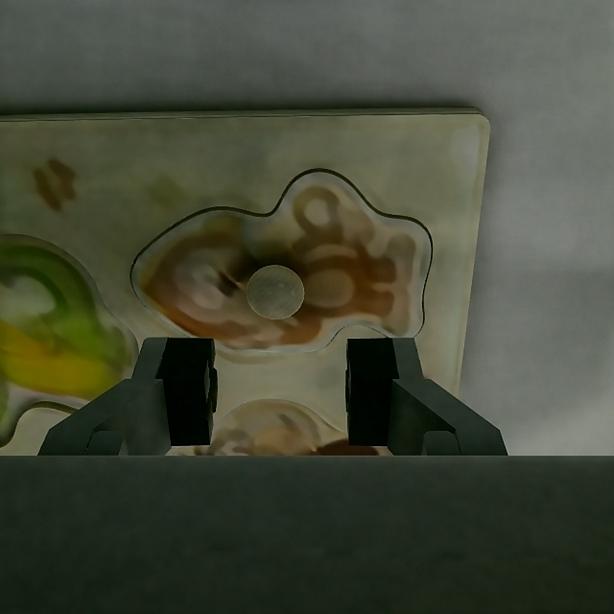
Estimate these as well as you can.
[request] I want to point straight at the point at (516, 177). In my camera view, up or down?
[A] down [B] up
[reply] [B]
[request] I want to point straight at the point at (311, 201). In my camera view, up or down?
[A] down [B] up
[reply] [B]
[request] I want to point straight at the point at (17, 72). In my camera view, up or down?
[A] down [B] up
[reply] [B]
